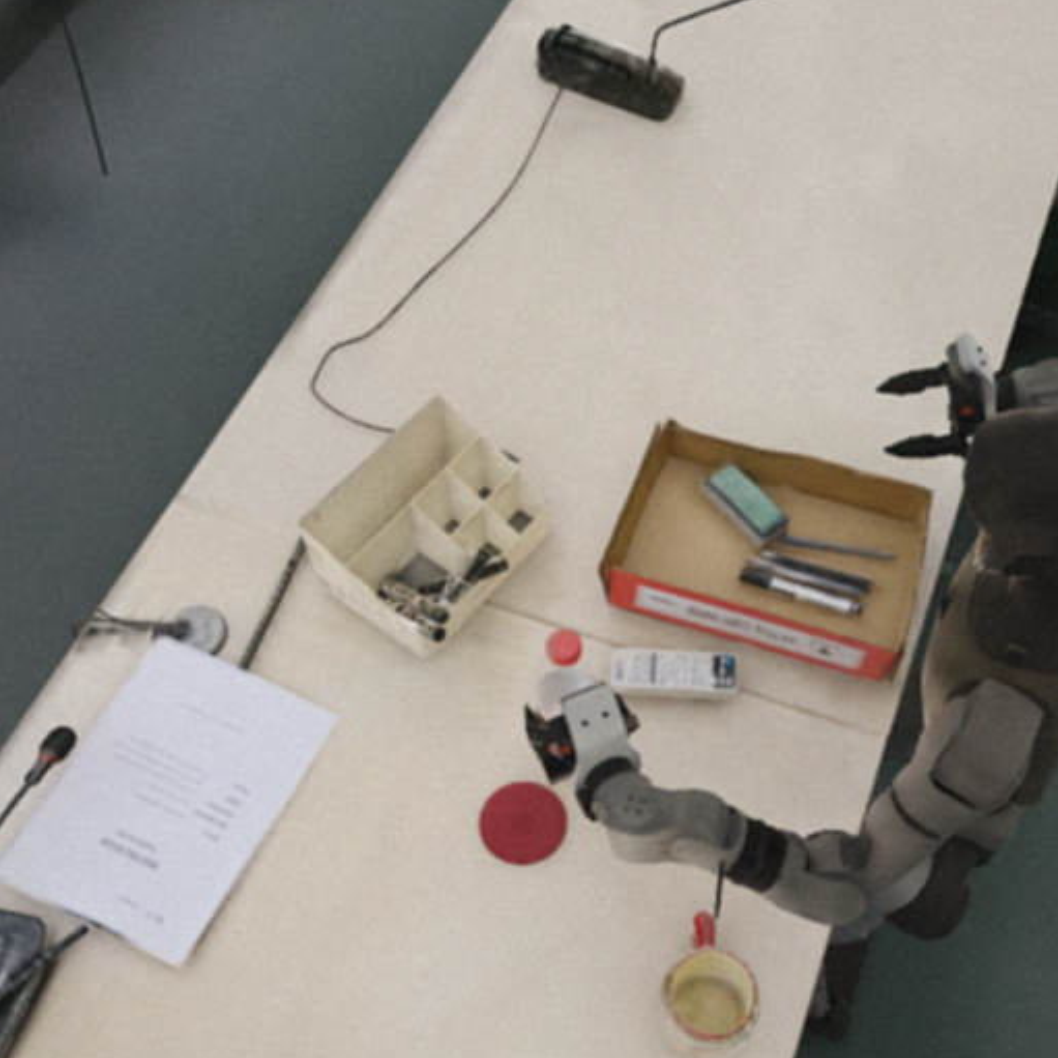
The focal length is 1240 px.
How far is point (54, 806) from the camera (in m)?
1.20
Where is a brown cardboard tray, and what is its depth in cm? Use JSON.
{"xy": [829, 500], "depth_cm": 147.9}
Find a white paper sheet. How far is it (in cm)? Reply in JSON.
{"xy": [164, 765], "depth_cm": 124.0}
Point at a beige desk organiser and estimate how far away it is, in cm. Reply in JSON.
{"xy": [415, 475], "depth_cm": 140.9}
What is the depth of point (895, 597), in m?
1.43
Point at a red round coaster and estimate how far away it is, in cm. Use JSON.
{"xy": [512, 810], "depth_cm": 126.5}
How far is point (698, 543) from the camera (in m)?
1.44
